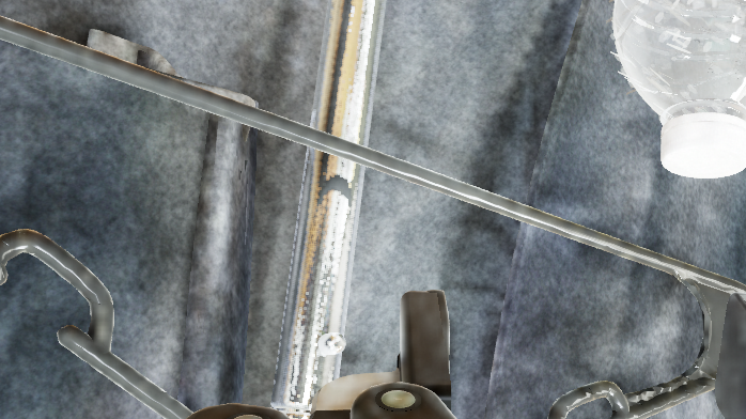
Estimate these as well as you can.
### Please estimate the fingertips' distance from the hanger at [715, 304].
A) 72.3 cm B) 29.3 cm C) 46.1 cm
B)

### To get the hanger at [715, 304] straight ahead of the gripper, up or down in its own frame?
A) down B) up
A)

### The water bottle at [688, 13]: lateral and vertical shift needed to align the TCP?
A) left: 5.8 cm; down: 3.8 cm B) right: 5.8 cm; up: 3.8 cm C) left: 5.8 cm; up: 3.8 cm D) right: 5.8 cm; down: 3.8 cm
B)

